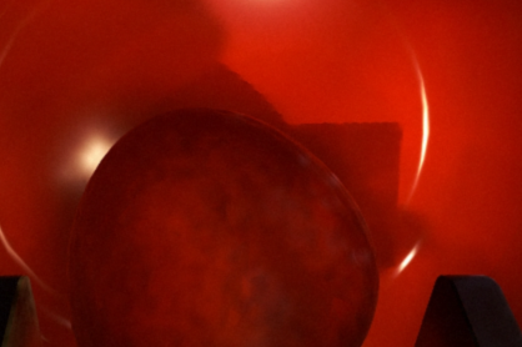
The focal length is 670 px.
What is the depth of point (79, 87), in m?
0.11
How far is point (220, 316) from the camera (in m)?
0.07
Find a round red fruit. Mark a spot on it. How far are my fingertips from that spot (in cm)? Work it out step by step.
Where the fingertips would meet: at (229, 295), depth ≈ 9.6 cm
Round red fruit: at (179, 229), depth ≈ 7.9 cm
Ahead = object depth − fingertip depth = 7.9 − 9.6 = -1.7 cm
Right of the fingertips ≈ -0.7 cm
Down from the fingertips ≈ -1.2 cm
Total distance = √(ahead² + right² + down²) = √((-1.7)² + (-0.7)² + (-1.2)²) = 2.2 cm
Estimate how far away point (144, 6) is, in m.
0.10
